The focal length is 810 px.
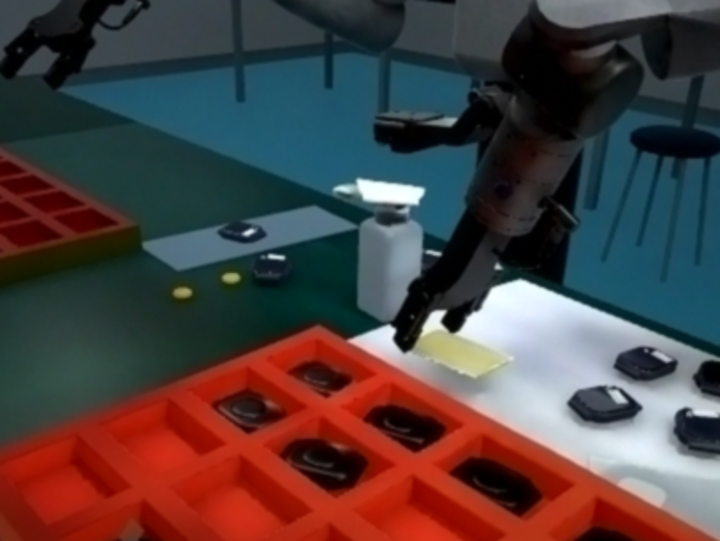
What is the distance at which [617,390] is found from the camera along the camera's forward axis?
0.673 m

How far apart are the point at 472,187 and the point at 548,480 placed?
0.221m

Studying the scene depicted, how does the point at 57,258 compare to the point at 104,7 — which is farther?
the point at 104,7

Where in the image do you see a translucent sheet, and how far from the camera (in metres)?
(280, 226), 1.054 metres

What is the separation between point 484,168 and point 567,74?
94 mm

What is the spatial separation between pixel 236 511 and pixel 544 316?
0.454 metres

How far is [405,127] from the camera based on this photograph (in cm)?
65.4

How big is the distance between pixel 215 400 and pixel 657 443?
34.5 cm

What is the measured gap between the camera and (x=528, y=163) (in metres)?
0.557

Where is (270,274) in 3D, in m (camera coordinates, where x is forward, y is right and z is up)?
(0.890, -0.098, -0.006)

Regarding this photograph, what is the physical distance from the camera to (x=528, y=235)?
3.289ft

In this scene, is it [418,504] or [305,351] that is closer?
[418,504]

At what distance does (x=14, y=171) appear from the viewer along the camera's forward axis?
117.8cm

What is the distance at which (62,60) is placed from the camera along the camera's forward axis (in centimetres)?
90.3

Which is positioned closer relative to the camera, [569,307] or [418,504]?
[418,504]

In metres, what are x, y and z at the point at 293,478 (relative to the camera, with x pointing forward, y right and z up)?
(0.477, -0.040, -0.125)

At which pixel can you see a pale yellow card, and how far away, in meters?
[444, 342], 0.706 meters

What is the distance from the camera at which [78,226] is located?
1.002 m

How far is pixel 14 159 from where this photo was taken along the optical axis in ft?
3.913
